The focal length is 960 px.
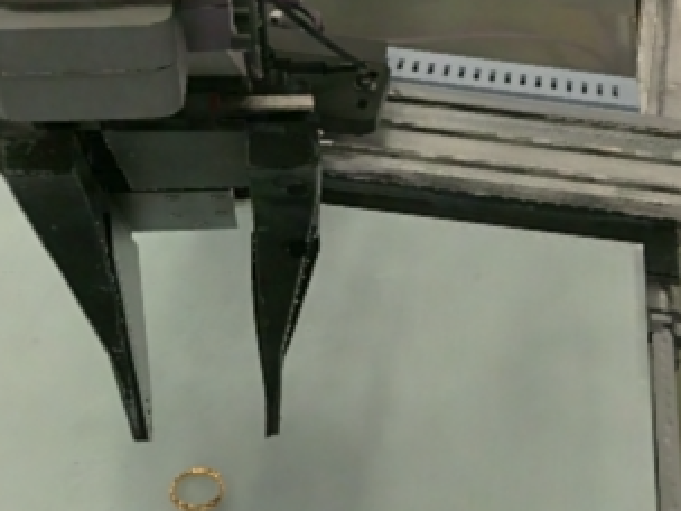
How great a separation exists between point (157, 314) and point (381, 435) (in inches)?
4.98

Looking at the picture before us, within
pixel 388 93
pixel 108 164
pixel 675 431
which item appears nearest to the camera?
pixel 108 164

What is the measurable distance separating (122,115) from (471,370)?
23.7 cm

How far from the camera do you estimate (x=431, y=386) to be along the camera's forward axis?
1.395 ft

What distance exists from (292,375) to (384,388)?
41 mm

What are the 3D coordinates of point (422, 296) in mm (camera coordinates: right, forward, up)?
(40, 471, -20)

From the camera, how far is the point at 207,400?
16.58 inches

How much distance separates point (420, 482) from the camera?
0.384 meters

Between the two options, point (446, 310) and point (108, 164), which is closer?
point (108, 164)

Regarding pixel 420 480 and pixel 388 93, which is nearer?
pixel 420 480

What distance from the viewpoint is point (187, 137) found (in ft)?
0.956

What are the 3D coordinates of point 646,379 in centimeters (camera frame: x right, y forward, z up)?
(14.0, 42.6, -5.6)

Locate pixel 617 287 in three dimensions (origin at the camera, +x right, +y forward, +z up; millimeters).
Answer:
(140, 475, -16)

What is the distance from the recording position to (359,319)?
459mm

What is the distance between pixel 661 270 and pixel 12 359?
0.329 meters

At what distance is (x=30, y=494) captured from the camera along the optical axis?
1.263ft

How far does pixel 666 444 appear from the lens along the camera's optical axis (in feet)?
1.385

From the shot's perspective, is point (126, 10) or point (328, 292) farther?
point (328, 292)

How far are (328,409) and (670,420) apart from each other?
162mm

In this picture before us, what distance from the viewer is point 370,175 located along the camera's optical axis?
1.852 feet

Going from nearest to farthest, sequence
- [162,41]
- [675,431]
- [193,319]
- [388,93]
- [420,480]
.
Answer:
[162,41] → [420,480] → [675,431] → [193,319] → [388,93]

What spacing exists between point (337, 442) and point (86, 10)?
8.65 inches

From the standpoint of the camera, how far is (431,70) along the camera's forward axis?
0.640 metres
